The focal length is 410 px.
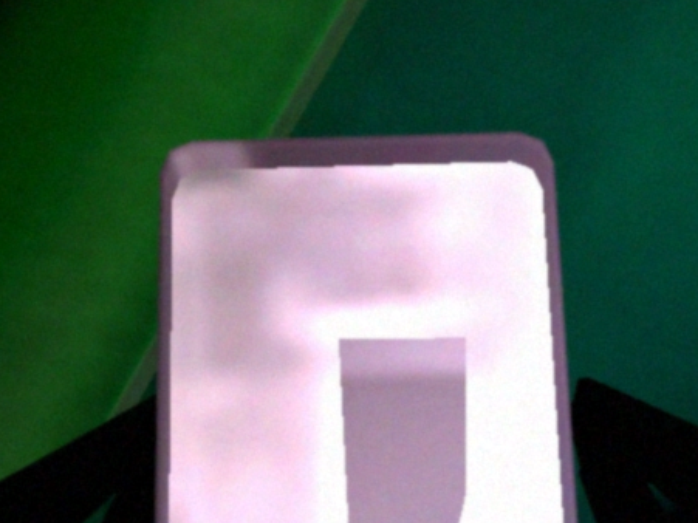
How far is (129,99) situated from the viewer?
0.695 feet

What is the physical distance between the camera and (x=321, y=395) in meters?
0.086

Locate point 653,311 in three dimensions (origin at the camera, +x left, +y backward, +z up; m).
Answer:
(-0.161, -0.219, -0.026)

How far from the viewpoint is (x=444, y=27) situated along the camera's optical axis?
7.96 inches

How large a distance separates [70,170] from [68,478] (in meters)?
0.203

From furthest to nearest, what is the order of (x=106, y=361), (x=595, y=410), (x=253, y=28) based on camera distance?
(x=106, y=361) → (x=253, y=28) → (x=595, y=410)

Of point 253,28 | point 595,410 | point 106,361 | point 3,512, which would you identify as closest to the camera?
point 3,512

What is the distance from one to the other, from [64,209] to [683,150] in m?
0.321

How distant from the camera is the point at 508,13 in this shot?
201 mm

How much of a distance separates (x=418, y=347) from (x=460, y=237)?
2.5 centimetres

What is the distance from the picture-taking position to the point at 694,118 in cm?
20.6

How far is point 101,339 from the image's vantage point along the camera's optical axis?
228 mm

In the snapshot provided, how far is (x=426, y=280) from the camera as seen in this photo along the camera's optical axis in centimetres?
8.7

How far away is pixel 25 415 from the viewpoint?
0.770 ft

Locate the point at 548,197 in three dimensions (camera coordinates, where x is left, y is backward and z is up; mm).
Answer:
(-42, -88, 14)

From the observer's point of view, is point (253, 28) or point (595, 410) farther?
point (253, 28)

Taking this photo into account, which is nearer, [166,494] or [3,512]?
[3,512]

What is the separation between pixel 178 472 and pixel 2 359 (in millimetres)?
215

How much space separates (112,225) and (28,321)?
0.072 m

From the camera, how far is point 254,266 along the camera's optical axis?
8.8cm

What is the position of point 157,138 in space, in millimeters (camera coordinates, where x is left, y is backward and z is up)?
(99, -214, 64)

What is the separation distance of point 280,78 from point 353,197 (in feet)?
0.489
